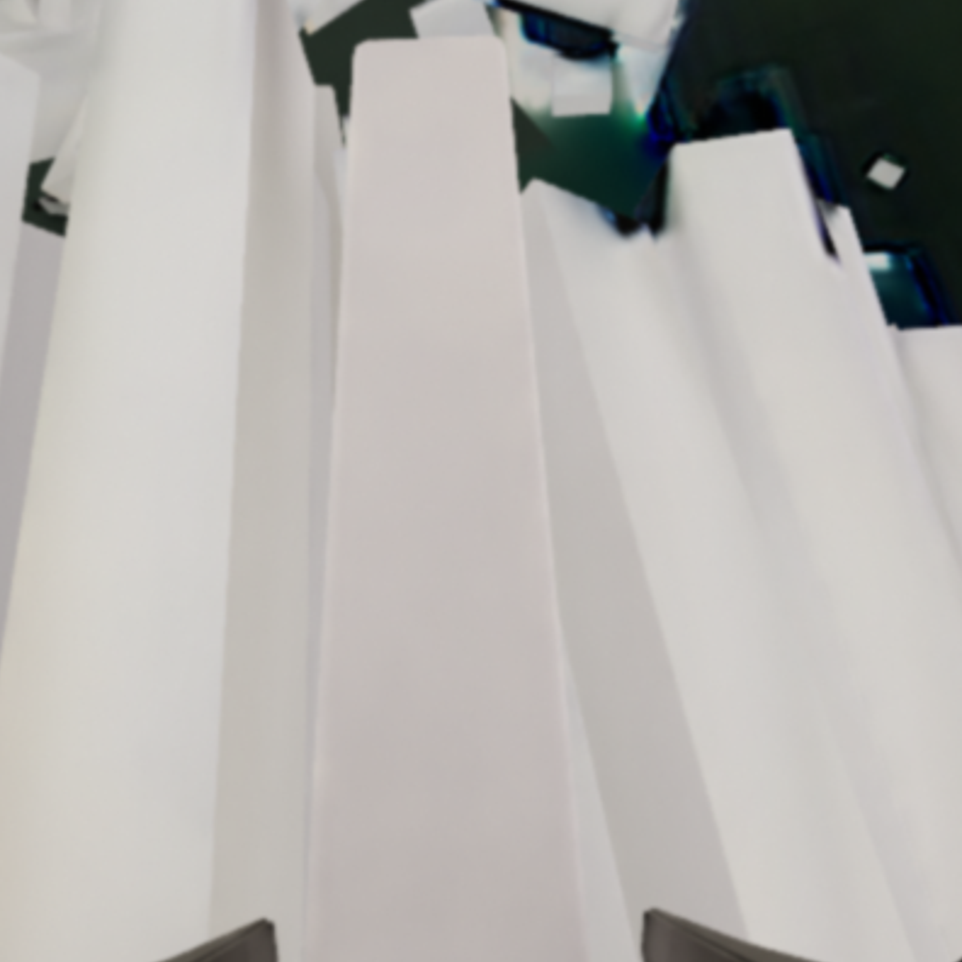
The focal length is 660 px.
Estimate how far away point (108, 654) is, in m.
0.164
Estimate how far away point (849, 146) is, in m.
1.017
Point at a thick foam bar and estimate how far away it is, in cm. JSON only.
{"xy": [74, 836], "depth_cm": 15.1}
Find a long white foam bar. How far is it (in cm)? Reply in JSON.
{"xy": [487, 917], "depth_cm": 11.8}
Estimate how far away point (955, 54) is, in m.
1.084
